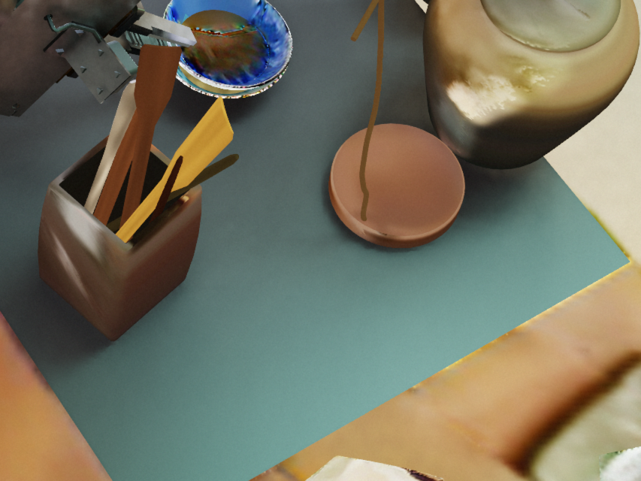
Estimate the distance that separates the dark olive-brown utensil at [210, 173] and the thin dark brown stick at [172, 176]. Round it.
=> That's roughly 3 centimetres.
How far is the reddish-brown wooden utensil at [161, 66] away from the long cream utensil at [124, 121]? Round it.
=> Just about 5 centimetres.
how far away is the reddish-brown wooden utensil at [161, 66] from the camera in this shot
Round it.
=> Its depth is about 109 centimetres.
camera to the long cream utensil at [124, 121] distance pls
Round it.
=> 111 centimetres, roughly.
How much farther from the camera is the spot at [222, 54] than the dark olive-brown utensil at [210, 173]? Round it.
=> Roughly 18 centimetres.
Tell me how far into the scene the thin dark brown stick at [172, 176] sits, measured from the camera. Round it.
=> It's 107 centimetres away.
